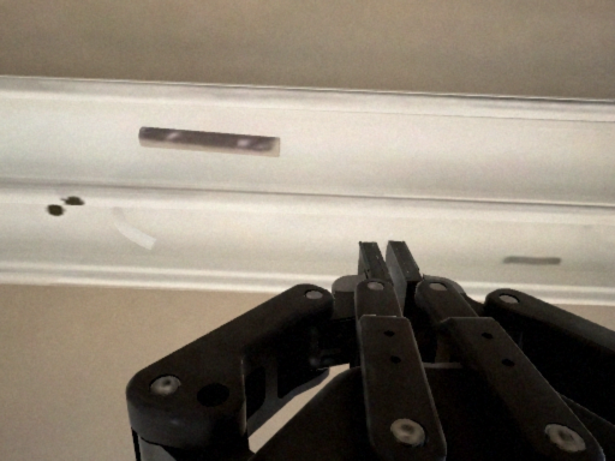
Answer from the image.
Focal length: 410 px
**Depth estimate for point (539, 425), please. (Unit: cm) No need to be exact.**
~7 cm

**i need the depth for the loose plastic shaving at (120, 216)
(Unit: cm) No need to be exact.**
~20 cm

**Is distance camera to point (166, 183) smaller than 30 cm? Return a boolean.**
true

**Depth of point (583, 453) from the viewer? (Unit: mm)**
~63 mm

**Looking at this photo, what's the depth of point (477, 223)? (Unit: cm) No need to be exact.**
~21 cm

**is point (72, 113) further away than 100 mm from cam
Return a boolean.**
true

